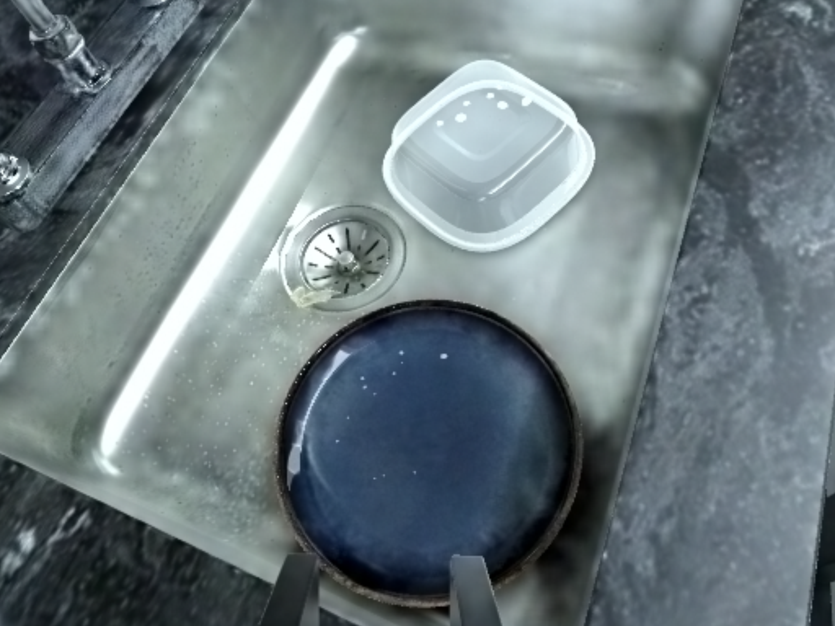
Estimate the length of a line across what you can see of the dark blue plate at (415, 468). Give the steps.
True size ≈ 22.5 cm
Edge pixels: (279, 501), (575, 402)
Apparent size = sqrt((575 - 279)^2 + (501 - 402)^2) = 312 px
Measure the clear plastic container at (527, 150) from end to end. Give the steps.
True size ≈ 16.1 cm
Edge pixels: (420, 223), (551, 93)
Apparent size = sqrt((551 - 420)^2 + (223 - 93)^2) = 185 px
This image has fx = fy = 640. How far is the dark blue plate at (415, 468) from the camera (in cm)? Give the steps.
Distance from the camera = focal length * true size / apparent size = 640 * 22.5 / 312 = 46.2 cm
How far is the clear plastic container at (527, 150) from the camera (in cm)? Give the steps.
Distance from the camera = focal length * true size / apparent size = 640 * 16.1 / 185 = 55.7 cm
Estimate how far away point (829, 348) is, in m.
0.33
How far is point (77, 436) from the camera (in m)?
0.50
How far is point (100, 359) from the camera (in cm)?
51.3
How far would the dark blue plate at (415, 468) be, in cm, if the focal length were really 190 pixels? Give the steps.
Distance from the camera = focal length * true size / apparent size = 190 * 22.5 / 312 = 13.7 cm
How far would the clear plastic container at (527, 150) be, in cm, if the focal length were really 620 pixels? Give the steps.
Distance from the camera = focal length * true size / apparent size = 620 * 16.1 / 185 = 54.0 cm
